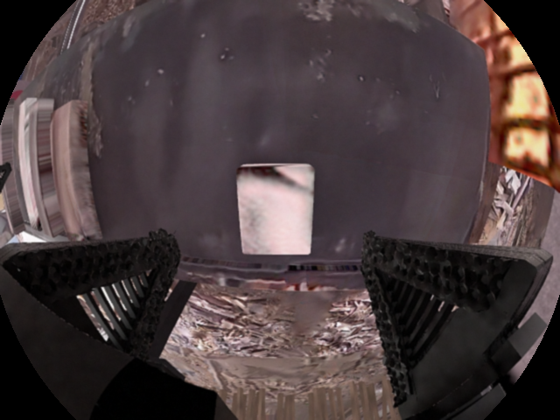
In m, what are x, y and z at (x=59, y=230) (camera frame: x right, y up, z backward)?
(-0.328, -0.031, -0.167)

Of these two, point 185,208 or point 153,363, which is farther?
point 153,363

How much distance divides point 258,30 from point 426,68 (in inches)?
6.21

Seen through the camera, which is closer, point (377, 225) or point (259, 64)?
point (259, 64)

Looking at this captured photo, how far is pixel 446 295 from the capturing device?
34 millimetres

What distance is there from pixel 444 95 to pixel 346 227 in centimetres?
17.0

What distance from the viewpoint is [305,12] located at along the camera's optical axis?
0.366ft

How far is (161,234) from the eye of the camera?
7.7 centimetres

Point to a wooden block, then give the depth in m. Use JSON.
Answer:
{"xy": [62, 139], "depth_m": 0.118}

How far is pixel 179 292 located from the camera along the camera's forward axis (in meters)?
0.53

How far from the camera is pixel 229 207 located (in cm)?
17.0

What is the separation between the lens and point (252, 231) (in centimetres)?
14.8

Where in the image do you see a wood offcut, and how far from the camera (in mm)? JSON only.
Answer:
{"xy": [281, 230], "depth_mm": 148}

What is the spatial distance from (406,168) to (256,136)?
0.13 meters

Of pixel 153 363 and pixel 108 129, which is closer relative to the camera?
pixel 108 129

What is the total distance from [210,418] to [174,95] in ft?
0.63

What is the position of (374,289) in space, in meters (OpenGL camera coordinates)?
(0.040, -0.033, -0.073)

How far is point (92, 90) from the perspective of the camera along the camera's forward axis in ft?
0.41

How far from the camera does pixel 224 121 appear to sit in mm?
146
